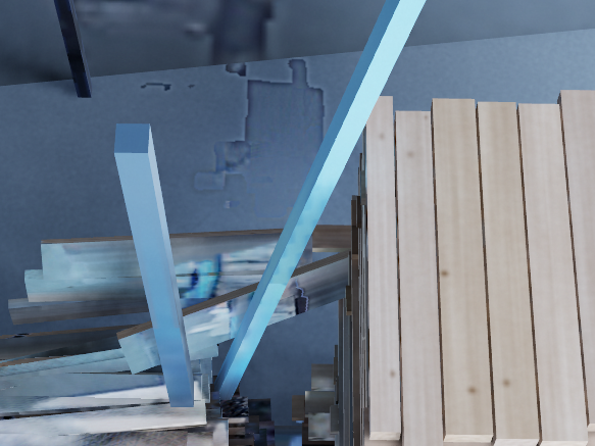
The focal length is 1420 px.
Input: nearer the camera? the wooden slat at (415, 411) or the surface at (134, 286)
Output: wooden slat at (415, 411)
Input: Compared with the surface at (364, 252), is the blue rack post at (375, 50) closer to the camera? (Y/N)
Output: Y
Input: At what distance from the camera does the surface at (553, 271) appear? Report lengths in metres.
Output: 1.98
